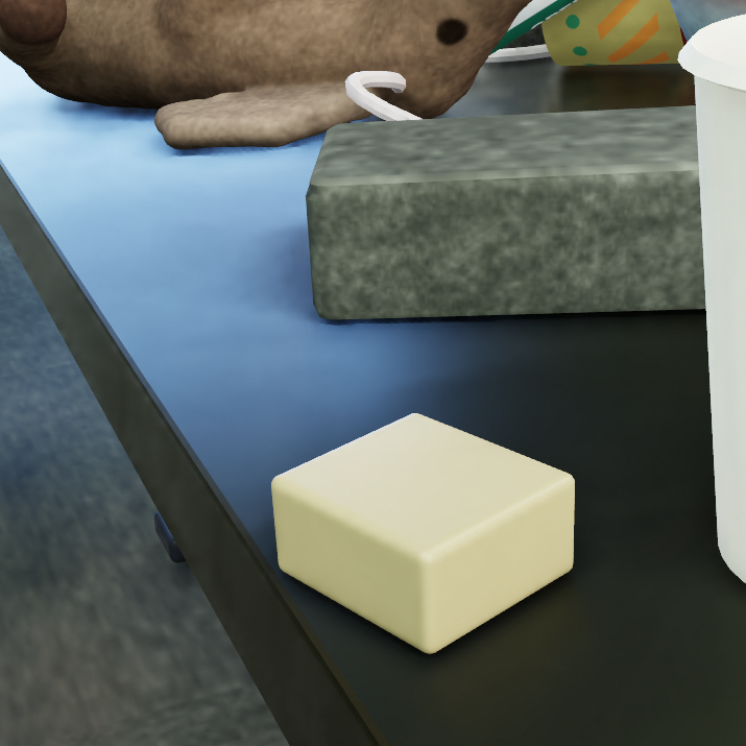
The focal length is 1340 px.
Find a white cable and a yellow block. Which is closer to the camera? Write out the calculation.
White cable: at (357, 78), depth ~ 39.2 cm
Yellow block: at (431, 543), depth ~ 17.2 cm
Compare the depths: 17.2 < 39.2
Answer: yellow block
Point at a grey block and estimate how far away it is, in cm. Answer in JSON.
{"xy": [628, 230], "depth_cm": 26.9}
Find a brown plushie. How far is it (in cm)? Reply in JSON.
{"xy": [177, 41], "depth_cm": 44.7}
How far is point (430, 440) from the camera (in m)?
0.198
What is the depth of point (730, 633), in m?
0.177
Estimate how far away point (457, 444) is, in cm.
19.6
